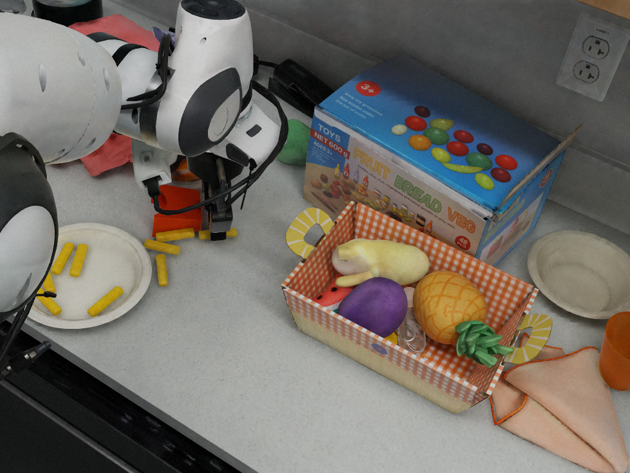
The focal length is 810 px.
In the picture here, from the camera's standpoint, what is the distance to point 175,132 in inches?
32.58

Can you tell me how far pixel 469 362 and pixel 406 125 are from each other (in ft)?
1.031

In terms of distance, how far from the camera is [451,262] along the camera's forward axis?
1.038 m

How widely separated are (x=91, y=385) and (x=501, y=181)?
0.577 meters

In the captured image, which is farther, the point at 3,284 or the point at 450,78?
the point at 450,78

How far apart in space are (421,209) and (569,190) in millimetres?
311

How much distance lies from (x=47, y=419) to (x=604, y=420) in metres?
0.740

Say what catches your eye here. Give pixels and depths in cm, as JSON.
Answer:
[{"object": "peach cloth", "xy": [574, 422], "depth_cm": 96.6}, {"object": "pineapple plushie", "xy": [446, 307], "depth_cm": 97.0}, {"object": "yellow banana plushie", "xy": [362, 256], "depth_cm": 100.1}, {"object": "beige bowl", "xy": [597, 287], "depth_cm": 113.7}]

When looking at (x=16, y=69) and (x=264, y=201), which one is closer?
(x=16, y=69)

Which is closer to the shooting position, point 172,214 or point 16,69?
point 16,69

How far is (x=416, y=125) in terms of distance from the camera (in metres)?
1.067

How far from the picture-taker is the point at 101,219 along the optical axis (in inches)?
45.22

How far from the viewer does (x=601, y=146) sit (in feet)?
3.842

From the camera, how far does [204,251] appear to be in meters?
1.124

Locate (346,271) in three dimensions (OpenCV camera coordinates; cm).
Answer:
(4.0, 4.4, 101.6)

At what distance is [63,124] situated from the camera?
58.0 centimetres

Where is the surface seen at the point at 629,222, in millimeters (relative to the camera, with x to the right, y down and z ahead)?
(466, -21, 1207)

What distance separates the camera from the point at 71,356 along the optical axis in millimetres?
1005
